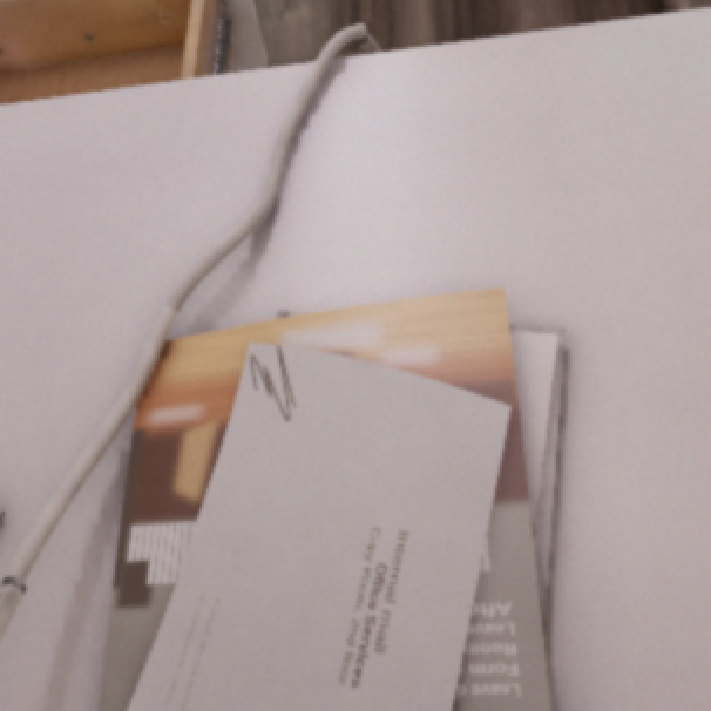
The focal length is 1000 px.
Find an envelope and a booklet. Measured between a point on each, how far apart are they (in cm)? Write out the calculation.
Envelope: at (256, 644), depth ≈ 46.3 cm
Booklet: at (543, 561), depth ≈ 47.6 cm
Offset in the image plane ≈ 14.1 cm
Depth offset = 47.6 - 46.3 = 1.3 cm
Total distance = √(offset in the image plane² + depth offset²) = √(14.1² + 1.3²) = 14.2 cm
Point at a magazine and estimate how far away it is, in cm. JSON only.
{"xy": [195, 395], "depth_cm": 55.8}
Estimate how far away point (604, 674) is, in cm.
45.2
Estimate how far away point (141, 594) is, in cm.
49.3
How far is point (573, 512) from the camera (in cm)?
49.8
